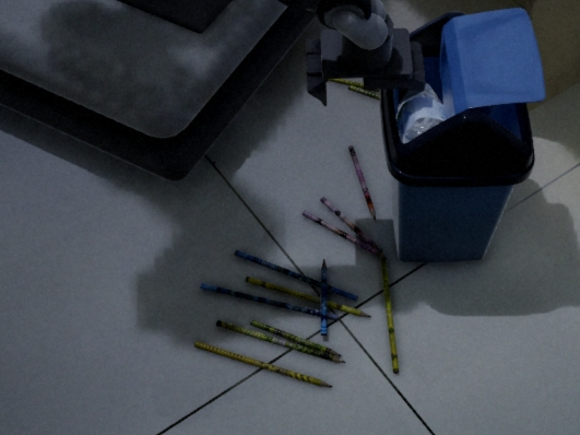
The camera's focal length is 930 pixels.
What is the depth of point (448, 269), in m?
1.256
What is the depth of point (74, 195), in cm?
130.0
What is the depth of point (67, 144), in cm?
135.4
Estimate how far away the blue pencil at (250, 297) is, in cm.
122.5
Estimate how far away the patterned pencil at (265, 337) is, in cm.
118.3
